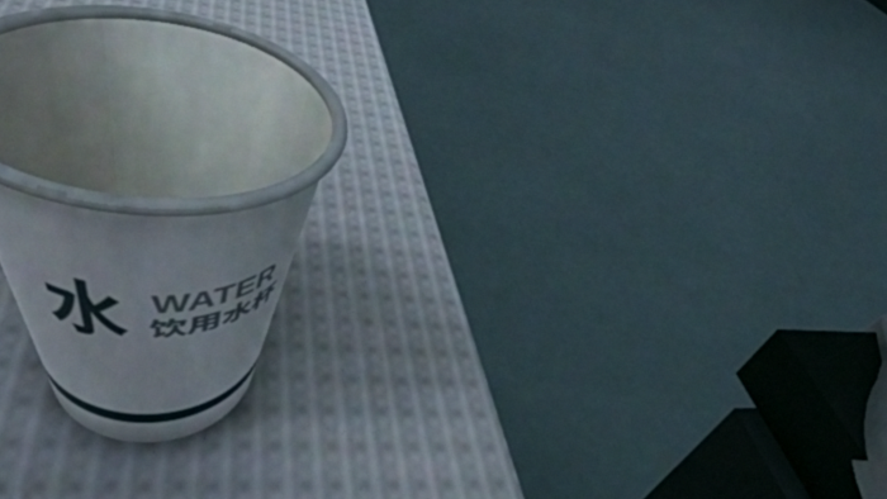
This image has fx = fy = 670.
the white paper cup width, estimated	7.3 cm
the white paper cup camera depth	11.3 cm
